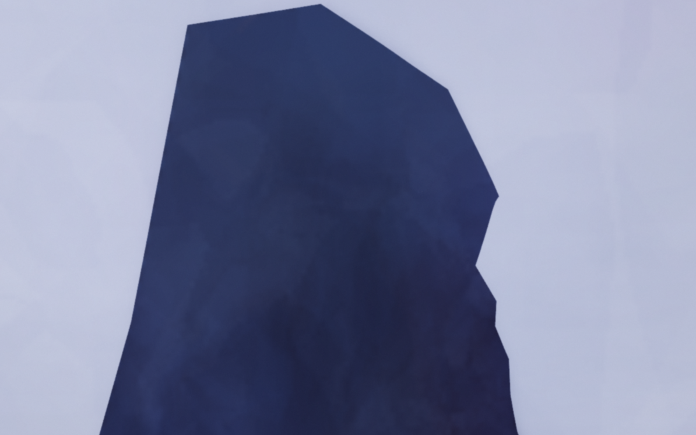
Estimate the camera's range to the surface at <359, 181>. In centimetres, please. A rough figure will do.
Maybe 13 cm.
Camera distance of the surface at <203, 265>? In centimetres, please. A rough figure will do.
It's about 13 cm away.
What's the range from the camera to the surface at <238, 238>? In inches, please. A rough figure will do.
Its depth is about 5 in.
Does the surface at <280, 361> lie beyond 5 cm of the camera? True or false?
true
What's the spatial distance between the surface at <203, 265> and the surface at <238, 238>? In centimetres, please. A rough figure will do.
About 1 cm.
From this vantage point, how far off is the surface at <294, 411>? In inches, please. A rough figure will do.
Depth: 4 in.
